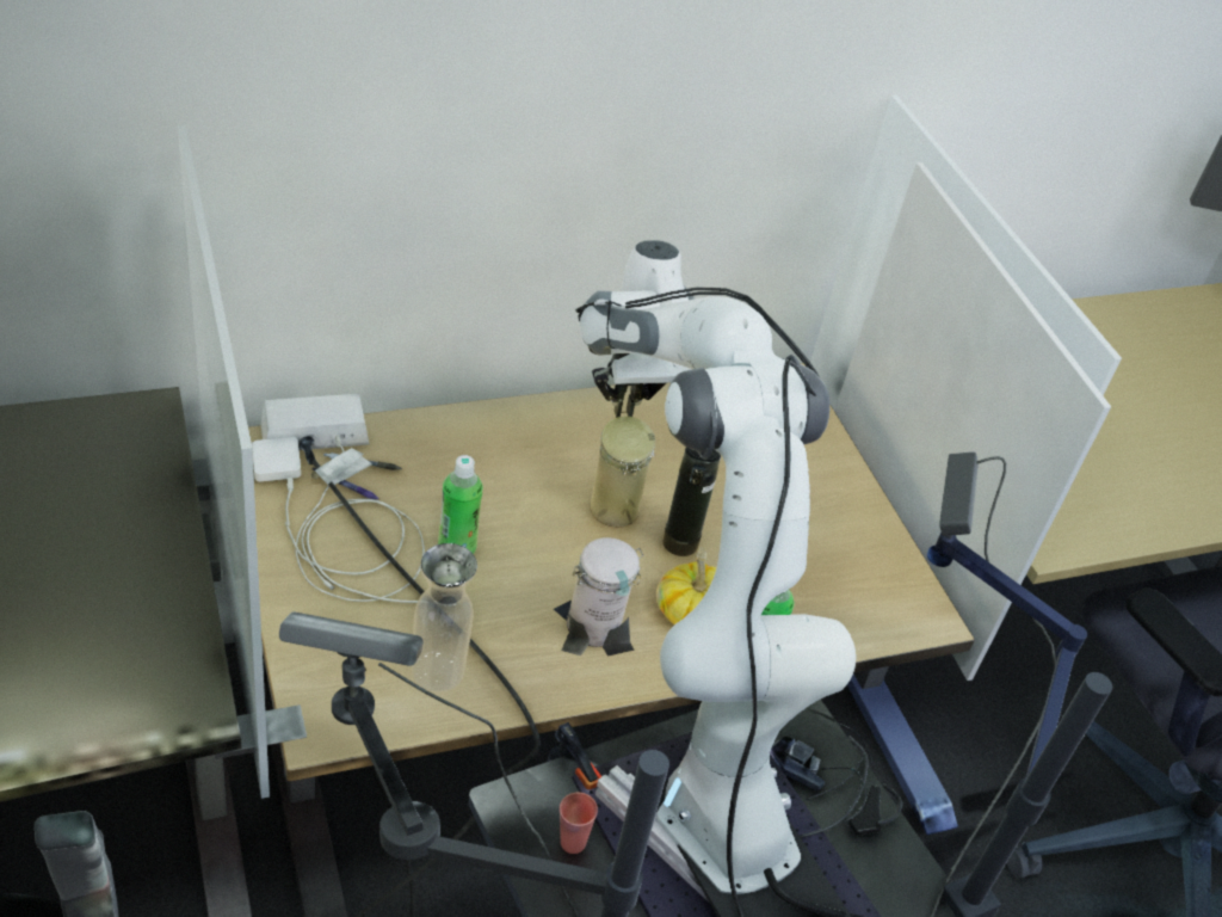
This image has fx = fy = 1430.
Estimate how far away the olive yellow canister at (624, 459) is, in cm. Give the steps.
True size ≈ 20.7 cm
Opposite edges: (614, 526), (632, 416)
Apparent size = √((632 − 614)² + (526 − 416)²) = 111 px
Distance from the camera = focal length × true size ÷ apparent size = 1430 × 20.7 ÷ 111 = 266.7 cm
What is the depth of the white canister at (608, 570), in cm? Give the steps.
True size ≈ 15.4 cm
Opposite edges: (584, 626), (621, 540)
Apparent size = √((621 − 584)² + (626 − 540)²) = 94 px
Distance from the camera = focal length × true size ÷ apparent size = 1430 × 15.4 ÷ 94 = 234.3 cm
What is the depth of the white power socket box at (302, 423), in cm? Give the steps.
True size ≈ 18.3 cm
Opposite edges: (261, 426), (363, 419)
Apparent size = √((363 − 261)² + (426 − 419)²) = 102 px
Distance from the camera = focal length × true size ÷ apparent size = 1430 × 18.3 ÷ 102 = 256.6 cm
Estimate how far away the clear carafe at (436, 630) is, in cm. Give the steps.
True size ≈ 8.8 cm
Opposite edges: (412, 629), (471, 633)
Apparent size = √((471 − 412)² + (633 − 629)²) = 59 px
Distance from the camera = focal length × true size ÷ apparent size = 1430 × 8.8 ÷ 59 = 213.3 cm
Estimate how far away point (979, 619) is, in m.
2.504
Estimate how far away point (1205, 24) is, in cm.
278.2
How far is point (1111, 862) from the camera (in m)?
3.039
